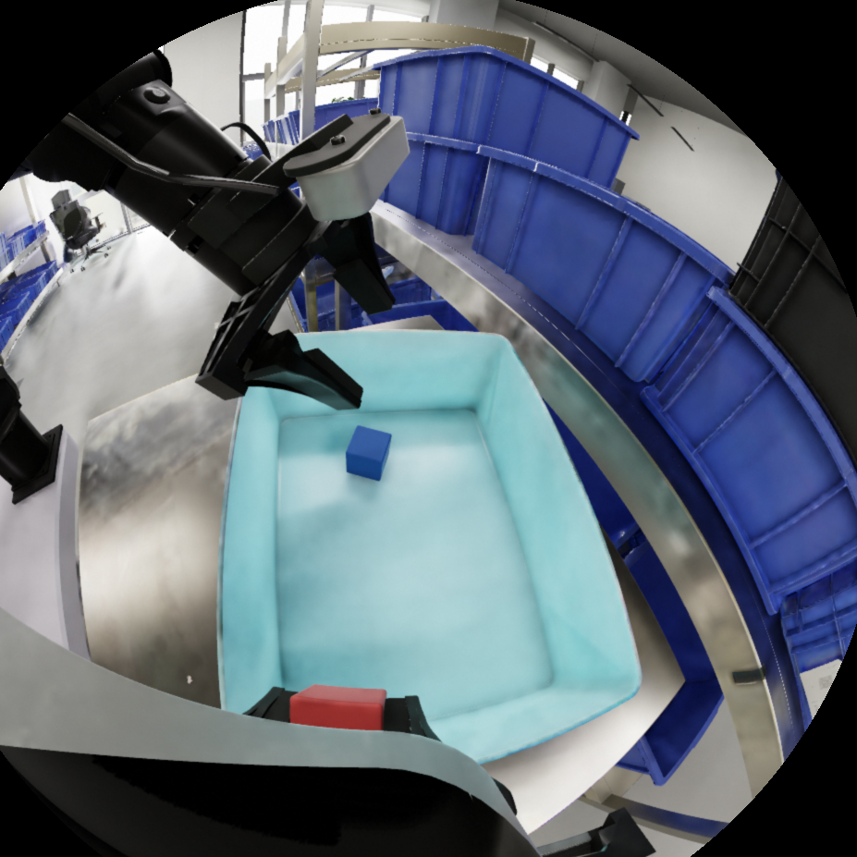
(1) if the hand moves 0.069m straight ahead, does it still fall short of the blue cube seen at <372, 455>
Solution: Yes
(2) which direction should the robot hand go, and how much, to face the blue cube seen at <372, 455> straight on
Answer in m.
Solution: 0.000m to the right, 0.122m up
